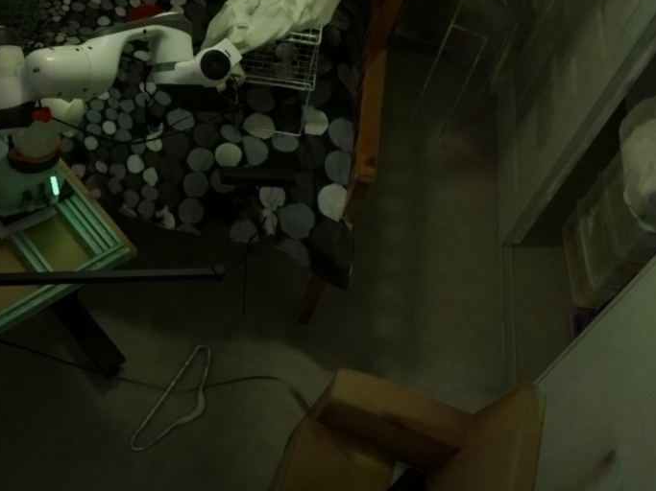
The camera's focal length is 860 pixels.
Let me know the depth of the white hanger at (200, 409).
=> 2.98 meters
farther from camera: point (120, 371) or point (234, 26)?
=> point (120, 371)
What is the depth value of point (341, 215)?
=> 2.70 meters
